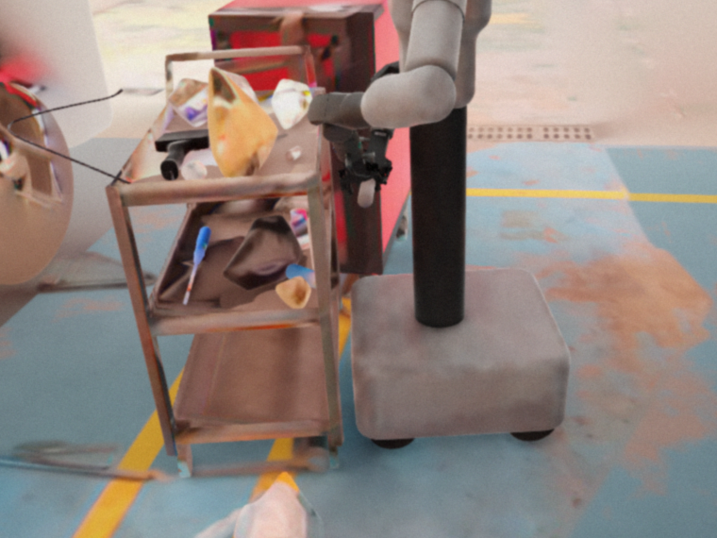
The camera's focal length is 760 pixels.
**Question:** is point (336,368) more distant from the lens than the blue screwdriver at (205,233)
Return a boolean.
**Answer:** False

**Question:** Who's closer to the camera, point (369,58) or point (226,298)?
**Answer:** Point (226,298) is closest.

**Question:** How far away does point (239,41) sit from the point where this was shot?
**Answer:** I'd say 6.8ft.

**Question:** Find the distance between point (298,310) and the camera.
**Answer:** Approximately 5.3ft.

